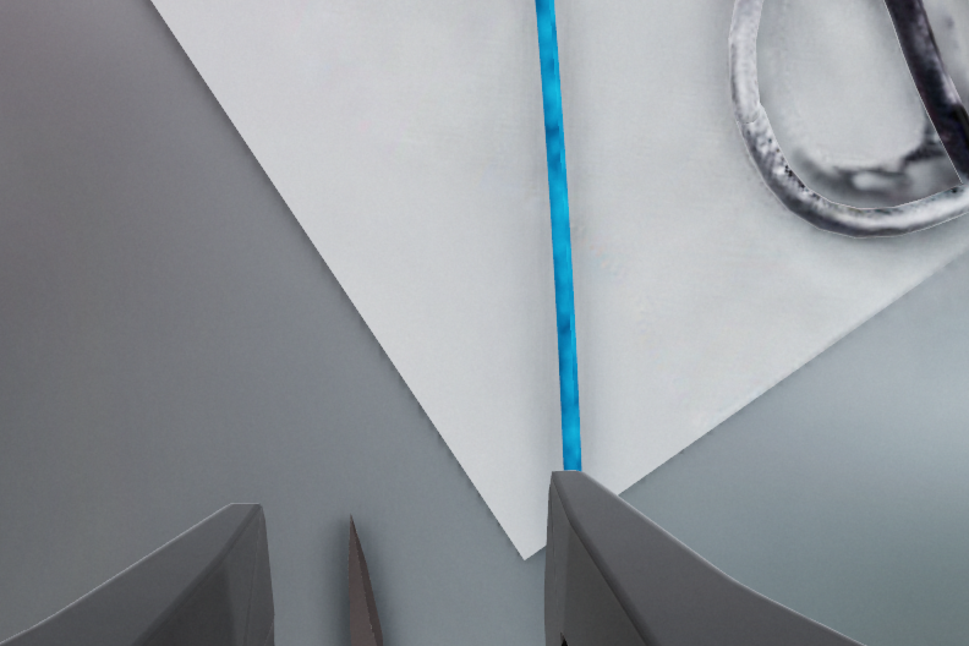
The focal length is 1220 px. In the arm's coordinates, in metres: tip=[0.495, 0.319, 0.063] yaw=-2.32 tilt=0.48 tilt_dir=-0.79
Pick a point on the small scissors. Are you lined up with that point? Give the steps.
Small scissors: pixel (362, 622)
Spot straight below the gripper: (418, 469)
Error right in the image ≈ -0.008 m
Error up in the image ≈ -0.022 m
Image right, in the arm's axes = (cos(yaw), sin(yaw)) = (cos(-2.32), sin(-2.32)) = (-0.681, -0.732)
Image up, in the arm's axes = (-sin(yaw), cos(yaw)) = (0.732, -0.681)
Move = error right * image right + error up * image up = -0.008 * (-0.681, -0.732) + (-0.022) * (0.732, -0.681) = (-0.011, 0.021) m
New position = tip + move = (0.495, 0.319) + (-0.011, 0.021) = (0.484, 0.340) m
Distance to move = sqrt((-0.011)^2 + 0.021^2) = 0.024 m
Lined up (within 0.02 m)? 0.024 >= 0.02, so no
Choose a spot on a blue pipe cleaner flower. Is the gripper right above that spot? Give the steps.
Blue pipe cleaner flower: pixel (548, 82)
Spot straight below the gripper: (418, 469)
Error right in the image ≈ 0.019 m
Error up in the image ≈ 0.056 m
Image right, in the arm's axes = (cos(yaw), sin(yaw)) = (cos(-2.32), sin(-2.32)) = (-0.681, -0.732)
Image up, in the arm's axes = (-sin(yaw), cos(yaw)) = (0.732, -0.681)
Move = error right * image right + error up * image up = 0.019 * (-0.681, -0.732) + 0.056 * (0.732, -0.681) = (0.028, -0.052) m
New position = tip + move = (0.495, 0.319) + (0.028, -0.052) = (0.523, 0.267) m
Distance to move = sqrt(0.028^2 + (-0.052)^2) = 0.059 m
Lined up (within 0.02 m)? 0.059 >= 0.02, so no
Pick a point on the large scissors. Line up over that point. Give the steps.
Large scissors: pixel (943, 115)
Spot straight below the gripper: (418, 469)
Error right in the image ≈ 0.075 m
Error up in the image ≈ 0.050 m
Image right, in the arm's axes = (cos(yaw), sin(yaw)) = (cos(-2.32), sin(-2.32)) = (-0.681, -0.732)
Image up, in the arm's axes = (-sin(yaw), cos(yaw)) = (0.732, -0.681)
Move = error right * image right + error up * image up = 0.075 * (-0.681, -0.732) + 0.050 * (0.732, -0.681) = (-0.014, -0.089) m
New position = tip + move = (0.495, 0.319) + (-0.014, -0.089) = (0.481, 0.230) m
Distance to move = sqrt((-0.014)^2 + (-0.089)^2) = 0.090 m
Already lined up (within 0.02 m)? 0.090 >= 0.02, so no
